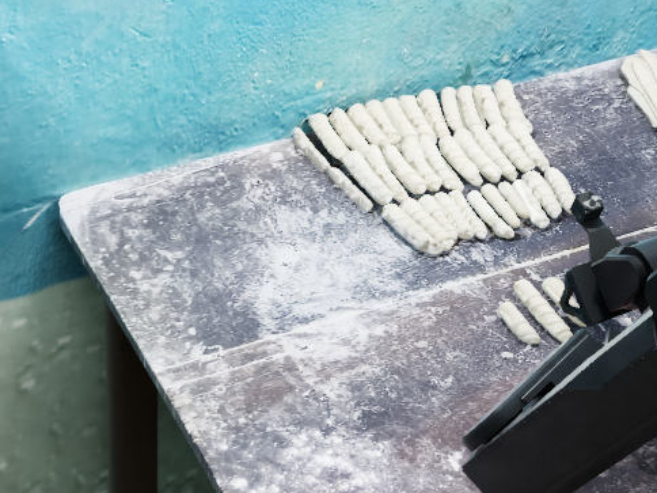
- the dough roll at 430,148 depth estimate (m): 2.04
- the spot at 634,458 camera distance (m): 1.71
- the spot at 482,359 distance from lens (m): 1.80
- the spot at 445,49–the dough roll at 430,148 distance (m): 0.16
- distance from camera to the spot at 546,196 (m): 2.01
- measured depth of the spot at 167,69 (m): 1.92
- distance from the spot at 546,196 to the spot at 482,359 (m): 0.30
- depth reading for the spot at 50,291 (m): 2.06
